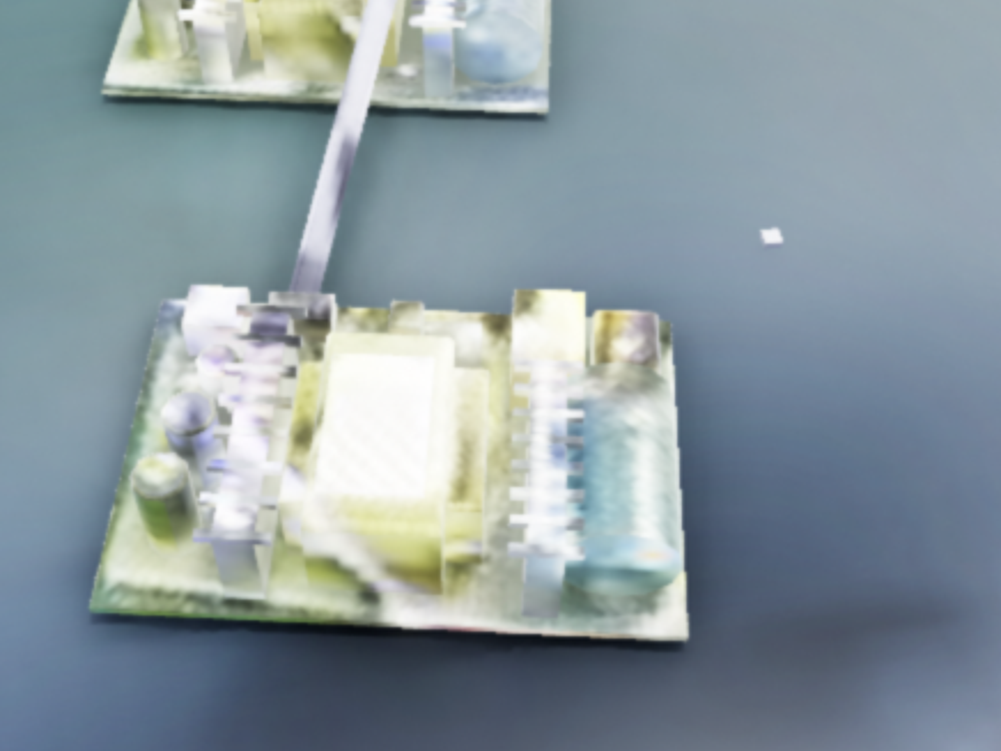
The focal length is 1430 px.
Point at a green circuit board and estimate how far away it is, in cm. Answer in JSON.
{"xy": [324, 467], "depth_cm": 24.2}
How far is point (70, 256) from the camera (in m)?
0.310
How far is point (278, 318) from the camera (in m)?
0.267
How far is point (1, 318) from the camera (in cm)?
29.9
